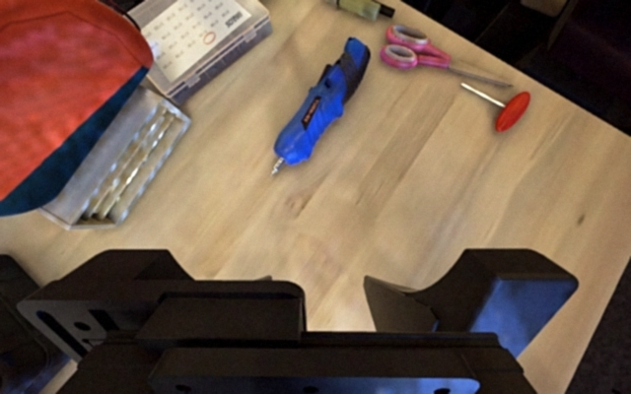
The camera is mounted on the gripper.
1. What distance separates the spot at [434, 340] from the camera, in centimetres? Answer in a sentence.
In camera coordinates, the spot at [434, 340] has a depth of 3.8 cm.
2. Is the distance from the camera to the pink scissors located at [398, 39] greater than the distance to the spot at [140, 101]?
yes
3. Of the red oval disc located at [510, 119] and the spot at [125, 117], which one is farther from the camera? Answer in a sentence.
Of the spot at [125, 117] and the red oval disc located at [510, 119], the one sitting further away is the red oval disc located at [510, 119].
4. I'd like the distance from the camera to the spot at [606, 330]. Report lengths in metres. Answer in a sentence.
The range from the camera to the spot at [606, 330] is 1.032 m.
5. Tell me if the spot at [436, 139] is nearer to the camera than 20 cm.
no
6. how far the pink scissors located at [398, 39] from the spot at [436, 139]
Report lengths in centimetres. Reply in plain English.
Straight-line distance, the pink scissors located at [398, 39] to the spot at [436, 139]: 16.5 cm.
